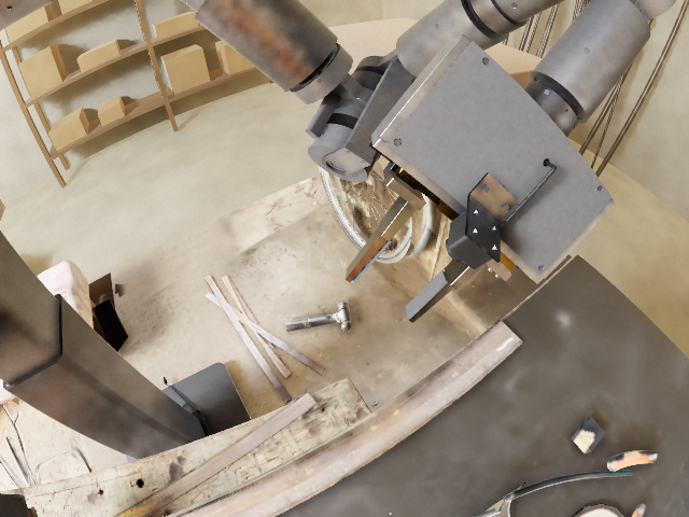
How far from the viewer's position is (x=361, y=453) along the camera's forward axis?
0.738 feet

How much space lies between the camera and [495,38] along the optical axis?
0.24 meters

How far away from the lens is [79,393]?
467mm

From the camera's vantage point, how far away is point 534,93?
17.4cm

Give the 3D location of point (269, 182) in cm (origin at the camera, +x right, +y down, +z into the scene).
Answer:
(-42.8, -43.4, 194.7)

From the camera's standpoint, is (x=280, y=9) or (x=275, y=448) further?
(x=275, y=448)

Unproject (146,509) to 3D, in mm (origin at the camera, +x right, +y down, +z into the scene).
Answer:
(-335, 426, 420)

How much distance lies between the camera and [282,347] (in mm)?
1245

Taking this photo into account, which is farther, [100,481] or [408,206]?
[100,481]

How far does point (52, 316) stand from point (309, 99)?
53.9 cm

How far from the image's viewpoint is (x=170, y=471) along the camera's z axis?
477 millimetres

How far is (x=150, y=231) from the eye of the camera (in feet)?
5.72

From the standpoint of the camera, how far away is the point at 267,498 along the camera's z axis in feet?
0.67

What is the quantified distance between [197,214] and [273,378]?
3.525 ft

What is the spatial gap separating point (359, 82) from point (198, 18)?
0.612 feet

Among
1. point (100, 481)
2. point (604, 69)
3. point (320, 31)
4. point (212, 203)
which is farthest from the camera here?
point (212, 203)

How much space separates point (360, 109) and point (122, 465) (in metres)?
0.69
